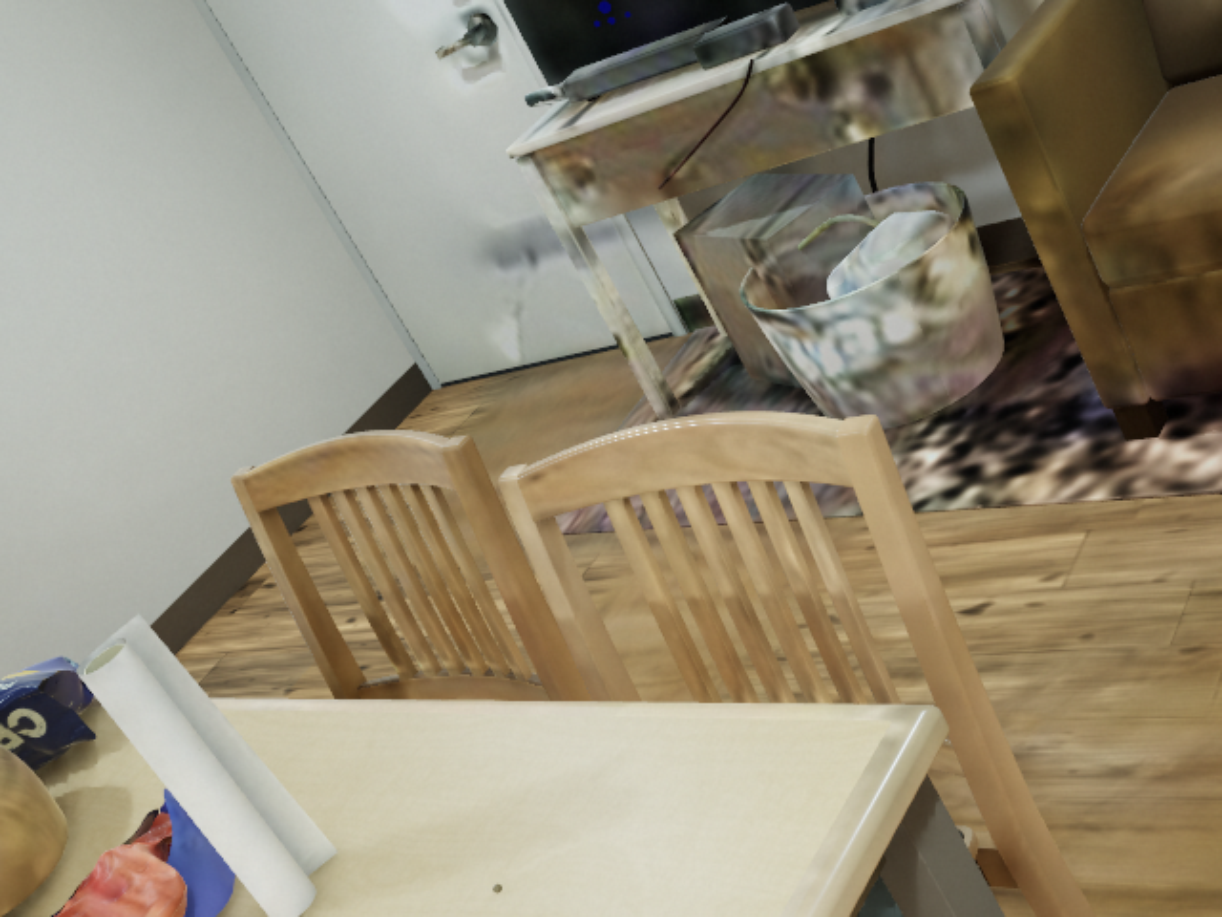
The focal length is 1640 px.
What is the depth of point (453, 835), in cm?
137.8
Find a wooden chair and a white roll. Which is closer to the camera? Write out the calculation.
Wooden chair: pixel (541, 484), depth ≈ 169.5 cm
White roll: pixel (262, 828), depth ≈ 137.1 cm
Comparison: 137.1 < 169.5
Closer: white roll
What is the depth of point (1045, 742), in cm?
233.6
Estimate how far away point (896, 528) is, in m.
1.438
